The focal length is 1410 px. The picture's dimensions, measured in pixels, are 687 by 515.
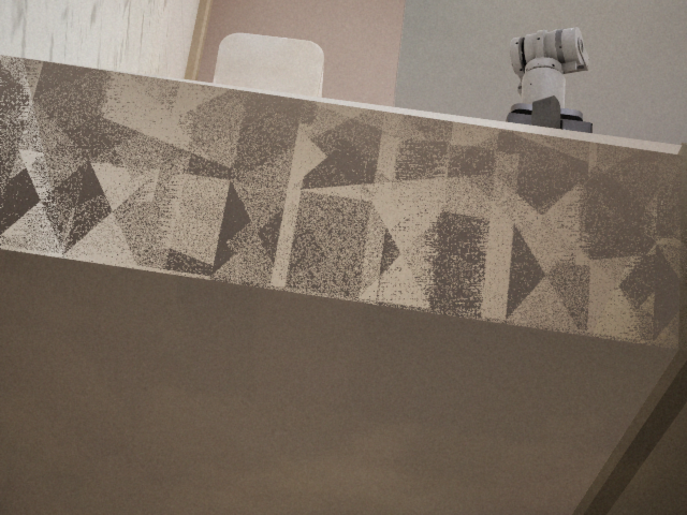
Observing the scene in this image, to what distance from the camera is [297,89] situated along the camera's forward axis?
327.1cm

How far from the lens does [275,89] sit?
326.6cm

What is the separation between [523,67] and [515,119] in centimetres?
24.8

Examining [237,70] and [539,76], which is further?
[237,70]

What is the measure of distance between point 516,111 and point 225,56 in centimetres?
73.6

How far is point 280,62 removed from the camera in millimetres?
3304

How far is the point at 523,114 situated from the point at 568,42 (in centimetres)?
24.7

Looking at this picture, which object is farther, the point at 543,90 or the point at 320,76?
the point at 320,76

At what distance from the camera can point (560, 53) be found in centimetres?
308.3

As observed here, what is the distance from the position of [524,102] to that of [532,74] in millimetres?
67

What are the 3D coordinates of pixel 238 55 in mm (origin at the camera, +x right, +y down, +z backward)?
(-245, -473, -3306)

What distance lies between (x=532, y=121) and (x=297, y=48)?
79.5 cm

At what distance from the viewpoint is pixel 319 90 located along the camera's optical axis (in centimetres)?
332.9

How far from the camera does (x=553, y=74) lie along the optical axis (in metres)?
3.06

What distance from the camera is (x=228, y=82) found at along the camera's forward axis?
3.27 metres

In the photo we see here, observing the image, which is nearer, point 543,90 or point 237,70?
point 543,90

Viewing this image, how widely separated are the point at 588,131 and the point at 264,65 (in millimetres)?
805

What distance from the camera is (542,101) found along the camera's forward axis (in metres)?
2.74

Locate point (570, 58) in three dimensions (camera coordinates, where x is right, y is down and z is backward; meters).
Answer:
(0.495, -0.434, -3.085)

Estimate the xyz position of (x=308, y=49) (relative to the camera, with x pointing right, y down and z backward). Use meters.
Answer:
(-0.082, -0.489, -3.327)

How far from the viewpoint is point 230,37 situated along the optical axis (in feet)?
10.93
